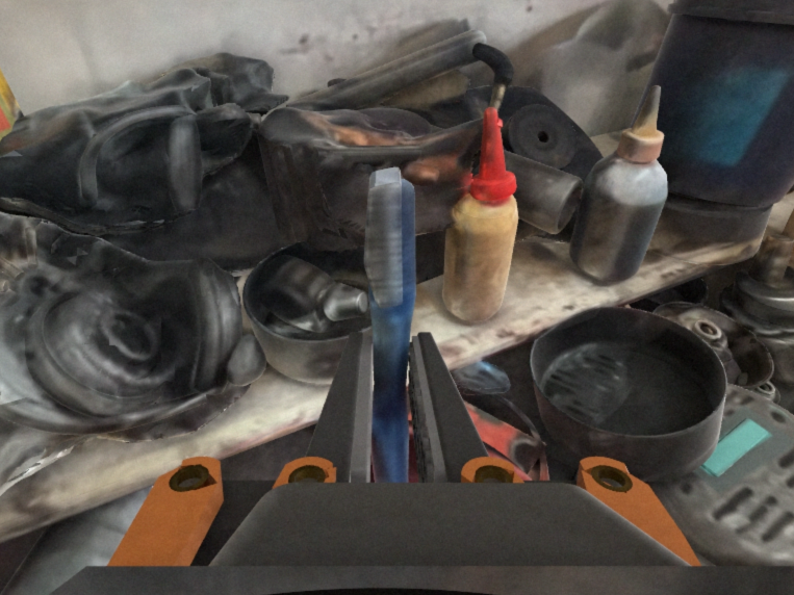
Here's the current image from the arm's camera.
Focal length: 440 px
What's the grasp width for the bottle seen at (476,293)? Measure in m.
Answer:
0.038 m
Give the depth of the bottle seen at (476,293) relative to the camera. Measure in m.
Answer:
0.257 m
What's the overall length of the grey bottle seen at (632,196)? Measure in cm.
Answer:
8.1 cm
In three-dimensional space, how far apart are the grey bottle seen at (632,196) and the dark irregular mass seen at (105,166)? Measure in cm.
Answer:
30.0 cm
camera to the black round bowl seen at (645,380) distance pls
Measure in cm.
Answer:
27.4 cm
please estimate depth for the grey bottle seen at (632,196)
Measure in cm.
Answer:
25.9 cm
